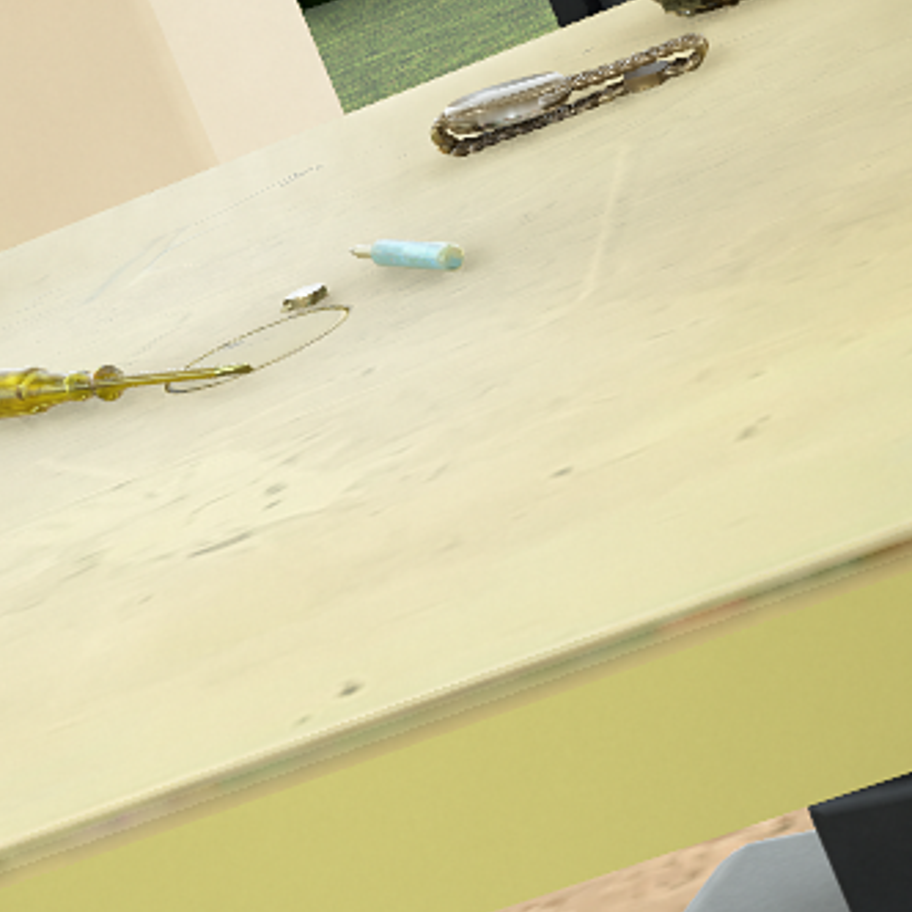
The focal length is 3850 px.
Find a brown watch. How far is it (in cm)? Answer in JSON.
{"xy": [495, 114], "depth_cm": 109.9}
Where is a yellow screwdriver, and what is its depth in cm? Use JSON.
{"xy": [9, 394], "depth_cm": 101.0}
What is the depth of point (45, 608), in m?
0.806
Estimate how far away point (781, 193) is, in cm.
88.8
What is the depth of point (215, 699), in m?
0.687
